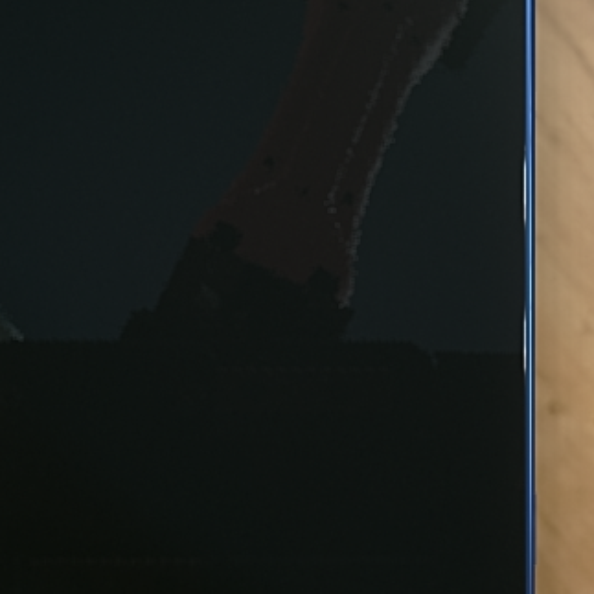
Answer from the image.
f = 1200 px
The point at (78, 194) appears at a camera distance of 6 in.
The point at (438, 556) appears at a camera distance of 6 in.
The point at (514, 574) appears at a camera distance of 6 in.
The point at (313, 368) appears at a camera distance of 6 in.
The point at (61, 339) appears at a camera distance of 6 in.
